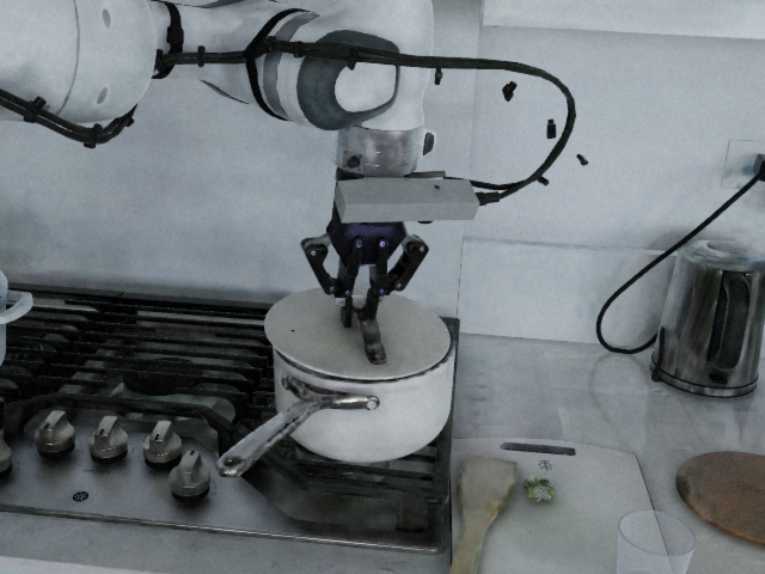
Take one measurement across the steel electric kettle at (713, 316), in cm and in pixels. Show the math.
Physical span ~ 20.3 cm
Endpoints: (705, 387), (722, 240)
Span in pixels = sqrt((722 - 705)**2 + (387 - 240)**2) = 148 px
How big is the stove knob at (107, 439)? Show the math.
Physical span ~ 4.7 cm
Endpoints: (107, 416), (107, 458)
Span in pixels = 458 - 416 = 42 px
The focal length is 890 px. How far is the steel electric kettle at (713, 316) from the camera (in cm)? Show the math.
Depth = focal length * physical span / span in pixels = 890 * 20.3 / 148 = 122.1 cm
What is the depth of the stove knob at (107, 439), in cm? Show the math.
Depth = focal length * physical span / span in pixels = 890 * 4.7 / 42 = 99.6 cm
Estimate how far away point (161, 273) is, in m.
1.421
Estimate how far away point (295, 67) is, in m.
0.739
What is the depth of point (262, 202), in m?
1.363
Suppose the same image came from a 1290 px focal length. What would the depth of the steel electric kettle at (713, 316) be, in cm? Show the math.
Depth = focal length * physical span / span in pixels = 1290 * 20.3 / 148 = 176.9 cm
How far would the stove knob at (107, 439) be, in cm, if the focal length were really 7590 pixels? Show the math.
Depth = focal length * physical span / span in pixels = 7590 * 4.7 / 42 = 849.4 cm
